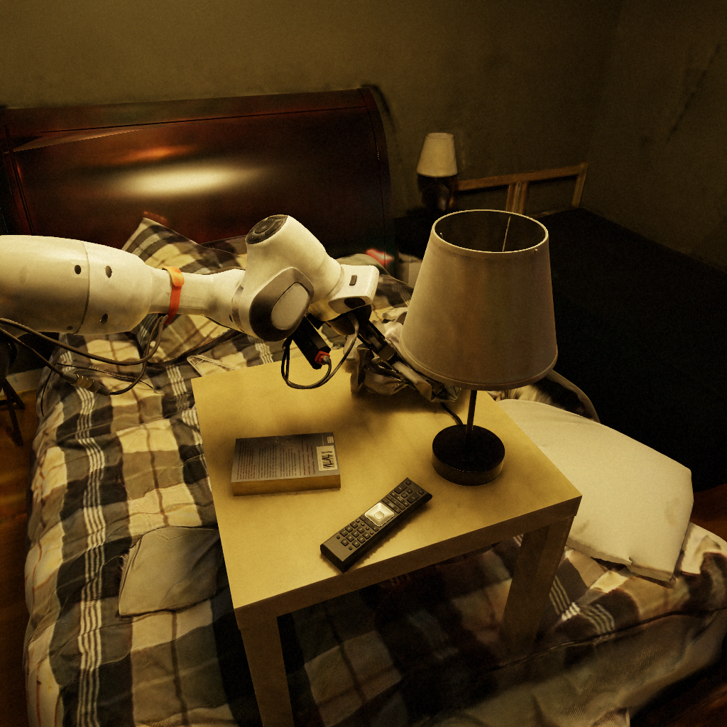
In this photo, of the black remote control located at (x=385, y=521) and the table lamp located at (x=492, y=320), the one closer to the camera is the table lamp.
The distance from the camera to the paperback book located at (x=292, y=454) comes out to 90 cm.
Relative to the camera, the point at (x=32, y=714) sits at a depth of 104 cm.
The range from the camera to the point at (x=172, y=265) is 199 cm.
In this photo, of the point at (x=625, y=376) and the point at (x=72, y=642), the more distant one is the point at (x=625, y=376).
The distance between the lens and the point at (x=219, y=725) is 96 cm.
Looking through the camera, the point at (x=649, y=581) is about 119 cm away.
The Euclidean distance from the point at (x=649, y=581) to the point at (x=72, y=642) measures 120 cm.
